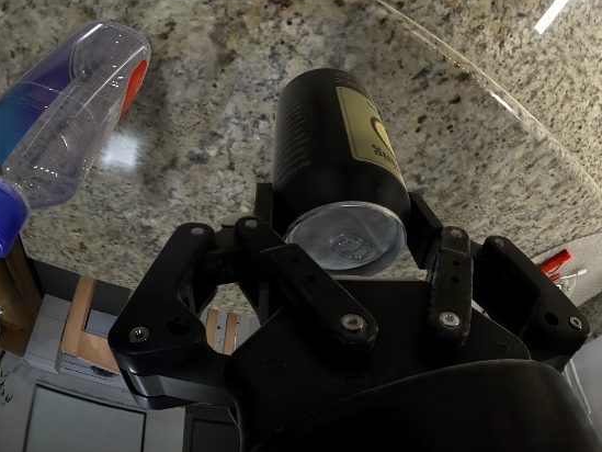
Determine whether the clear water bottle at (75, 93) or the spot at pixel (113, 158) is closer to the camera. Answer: the clear water bottle at (75, 93)
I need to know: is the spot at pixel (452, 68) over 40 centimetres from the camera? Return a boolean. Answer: false
